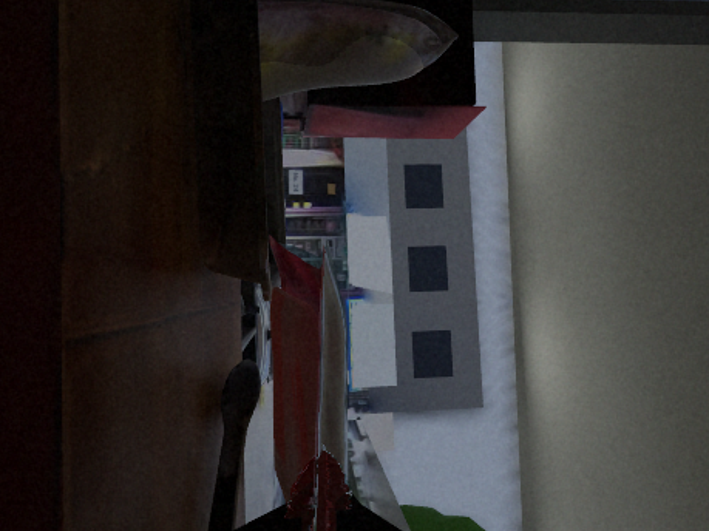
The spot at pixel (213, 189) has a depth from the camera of 13.3 inches.
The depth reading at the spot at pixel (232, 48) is 13.0 inches.
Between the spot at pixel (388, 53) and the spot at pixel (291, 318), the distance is 12.4 inches.
